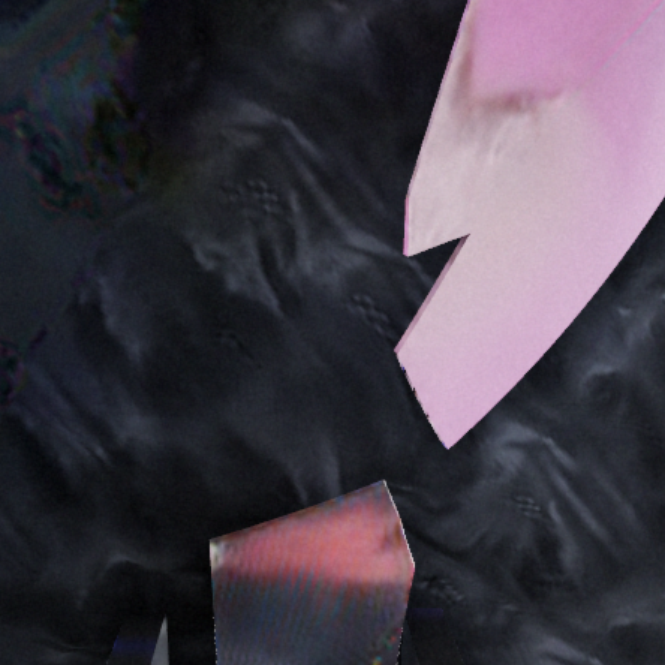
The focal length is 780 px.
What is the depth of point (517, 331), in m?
0.118
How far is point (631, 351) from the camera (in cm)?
15.0
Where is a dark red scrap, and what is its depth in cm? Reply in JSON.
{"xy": [300, 653], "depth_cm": 14.3}
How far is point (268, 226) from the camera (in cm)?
13.8
